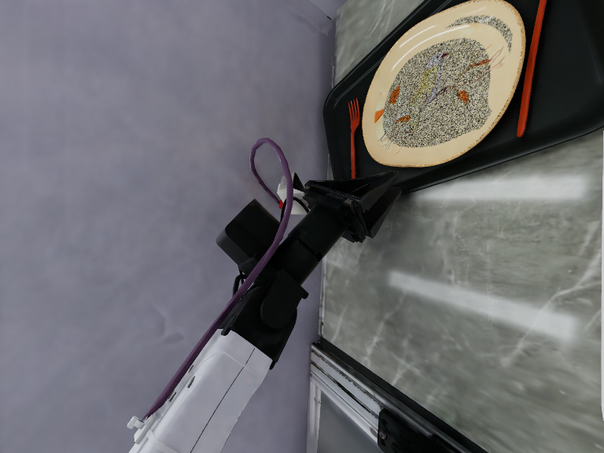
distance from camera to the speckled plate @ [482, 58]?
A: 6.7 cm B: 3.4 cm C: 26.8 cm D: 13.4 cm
C
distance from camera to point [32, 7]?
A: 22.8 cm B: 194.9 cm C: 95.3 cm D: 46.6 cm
A
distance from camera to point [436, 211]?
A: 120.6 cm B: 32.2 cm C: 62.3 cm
B
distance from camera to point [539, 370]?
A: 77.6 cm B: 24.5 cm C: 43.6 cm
B
